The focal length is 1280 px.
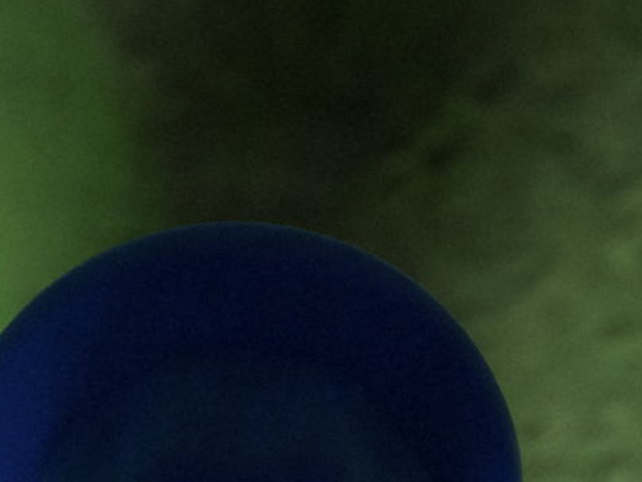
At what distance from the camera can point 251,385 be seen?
0.362 ft

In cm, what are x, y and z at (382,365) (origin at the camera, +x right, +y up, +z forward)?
(0.6, -1.1, 11.5)

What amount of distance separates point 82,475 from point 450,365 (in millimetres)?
35

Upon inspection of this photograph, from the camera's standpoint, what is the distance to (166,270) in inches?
4.47

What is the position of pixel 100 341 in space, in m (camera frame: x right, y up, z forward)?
(-0.020, -0.009, 0.114)

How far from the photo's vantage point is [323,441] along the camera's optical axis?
0.103m

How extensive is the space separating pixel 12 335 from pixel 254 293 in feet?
0.075

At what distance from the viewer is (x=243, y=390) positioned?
0.109m

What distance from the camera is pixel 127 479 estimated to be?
0.332ft

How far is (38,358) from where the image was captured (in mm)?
115

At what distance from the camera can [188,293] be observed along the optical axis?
0.372ft

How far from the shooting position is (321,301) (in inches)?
4.50

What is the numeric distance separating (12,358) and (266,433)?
0.088 ft

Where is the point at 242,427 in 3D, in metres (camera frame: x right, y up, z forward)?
(-0.006, -0.015, 0.104)

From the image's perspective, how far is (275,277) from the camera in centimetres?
11.4
